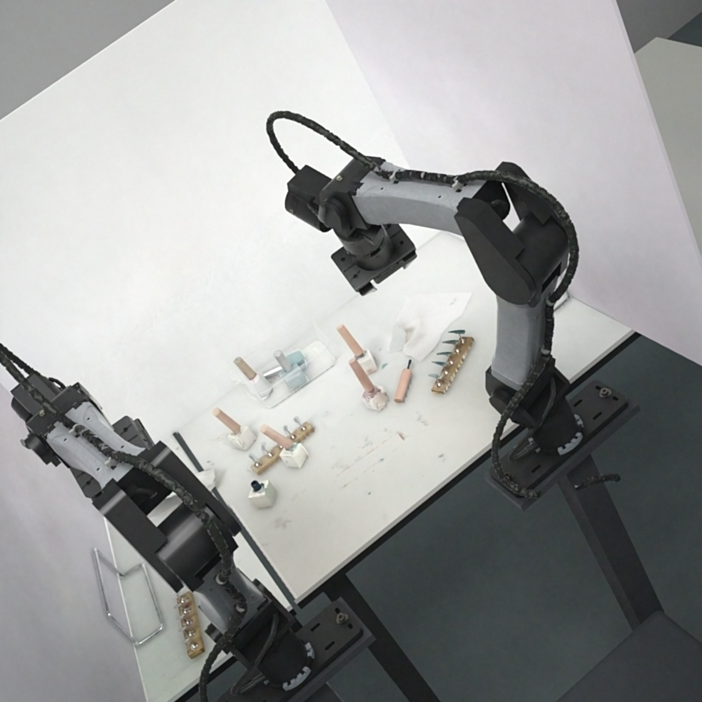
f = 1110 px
Query: How far would I have to move to get from the white square nail polish bottle seen at <258, 491> to the wooden strip seen at <194, 647> in a straight line? Tell me briefly.
Result: roughly 0.25 meters
Query: Depth ordering question: the spot at pixel <214, 498> in front of the wooden strip seen at <194, 647> relative to the camera?
Result: yep
Query: distance camera the spot at pixel <535, 347>
Tell me briefly.
Result: Estimated at 1.31 meters.
